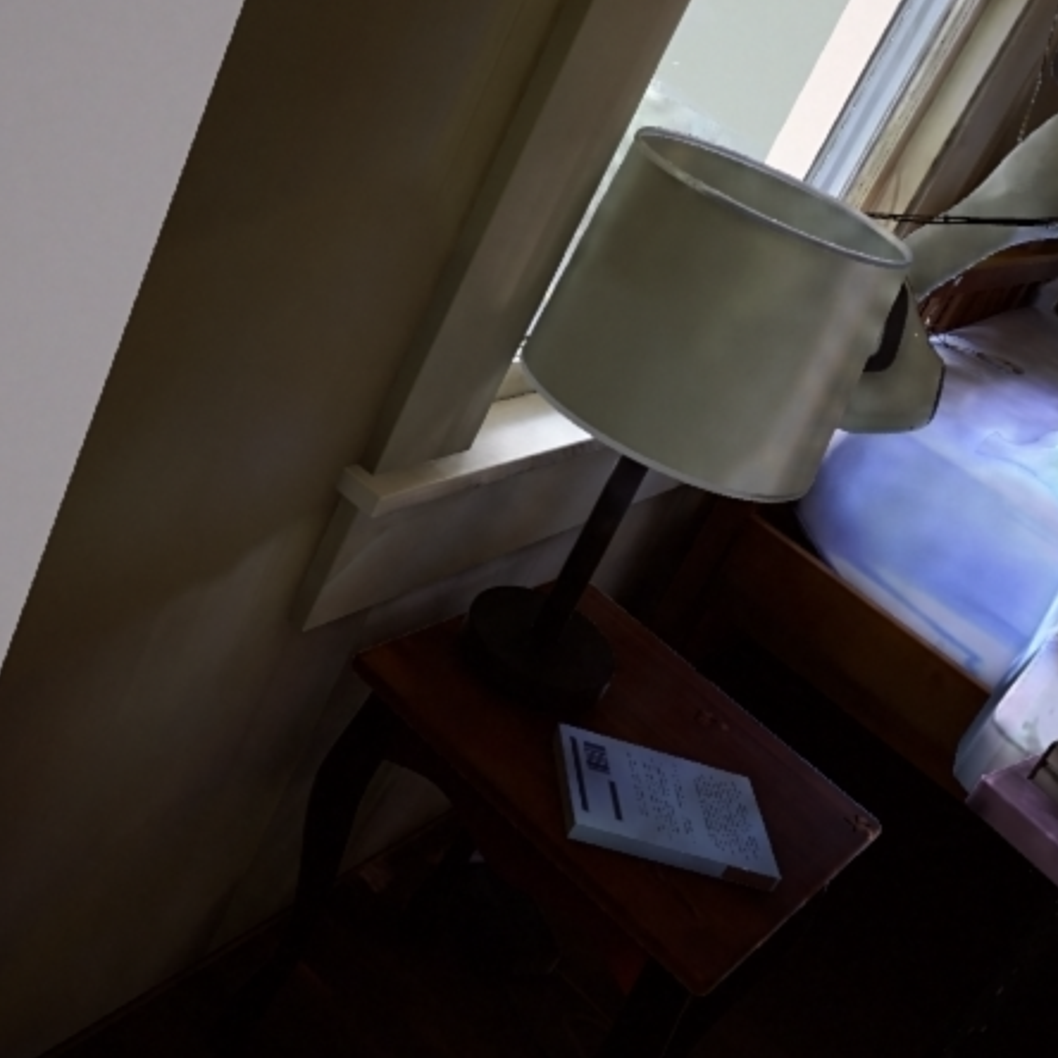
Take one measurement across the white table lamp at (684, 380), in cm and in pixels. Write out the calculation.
True size: about 54.3 cm
Edges: (522, 706), (787, 174)
Size in the image = sqrt((787 - 522)^2 + (706 - 174)^2) = 594 px
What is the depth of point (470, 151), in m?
1.103
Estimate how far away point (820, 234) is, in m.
1.377
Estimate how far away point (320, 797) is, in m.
1.379
